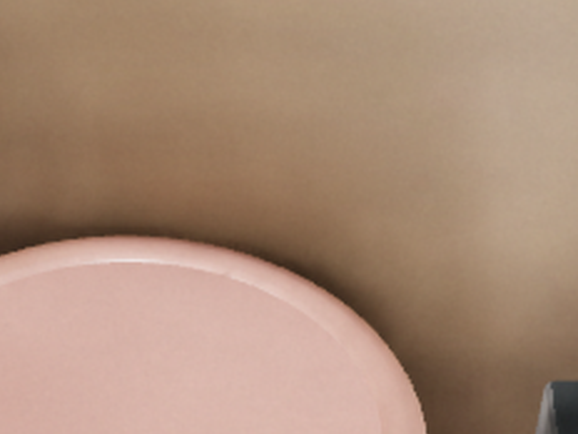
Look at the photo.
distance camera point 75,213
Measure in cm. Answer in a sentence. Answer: The z-distance from the camera to point 75,213 is 12.9cm.
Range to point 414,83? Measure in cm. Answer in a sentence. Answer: The z-distance from the camera to point 414,83 is 11.6cm.
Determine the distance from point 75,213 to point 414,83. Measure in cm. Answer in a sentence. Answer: The distance of point 75,213 from point 414,83 is about 2.4cm.
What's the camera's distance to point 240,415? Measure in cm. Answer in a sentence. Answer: Point 240,415 appears at a camera distance of 11.7cm.
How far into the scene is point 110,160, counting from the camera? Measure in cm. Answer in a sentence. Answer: Measured from the camera, point 110,160 is 12.5cm away.
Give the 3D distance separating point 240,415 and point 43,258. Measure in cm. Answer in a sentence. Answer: From point 240,415 to point 43,258 it is 1.7cm.
